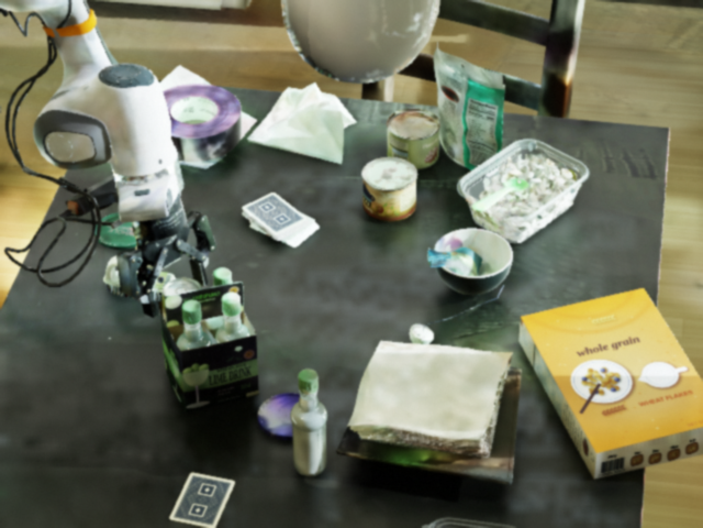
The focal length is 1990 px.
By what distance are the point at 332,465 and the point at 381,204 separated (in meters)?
0.54

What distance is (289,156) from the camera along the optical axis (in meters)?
3.21

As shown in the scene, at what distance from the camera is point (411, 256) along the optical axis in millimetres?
3010

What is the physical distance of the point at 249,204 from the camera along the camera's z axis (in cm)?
307.9

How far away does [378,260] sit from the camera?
118.26 inches

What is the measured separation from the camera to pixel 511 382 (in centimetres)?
273.7

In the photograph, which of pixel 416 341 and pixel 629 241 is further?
pixel 629 241

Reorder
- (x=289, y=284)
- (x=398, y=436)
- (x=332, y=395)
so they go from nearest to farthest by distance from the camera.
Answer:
(x=398, y=436)
(x=332, y=395)
(x=289, y=284)

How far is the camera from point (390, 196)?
3.04 metres

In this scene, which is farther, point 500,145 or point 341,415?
point 500,145

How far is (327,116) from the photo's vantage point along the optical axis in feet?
10.61

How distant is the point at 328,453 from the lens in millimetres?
2686

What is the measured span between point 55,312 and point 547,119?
89.9 cm

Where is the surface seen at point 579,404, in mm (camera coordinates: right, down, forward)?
(308, 189, 2688)

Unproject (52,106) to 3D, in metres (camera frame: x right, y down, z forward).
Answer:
(-0.390, -0.205, 2.591)

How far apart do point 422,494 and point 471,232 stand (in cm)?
48.9

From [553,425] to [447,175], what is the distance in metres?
0.58
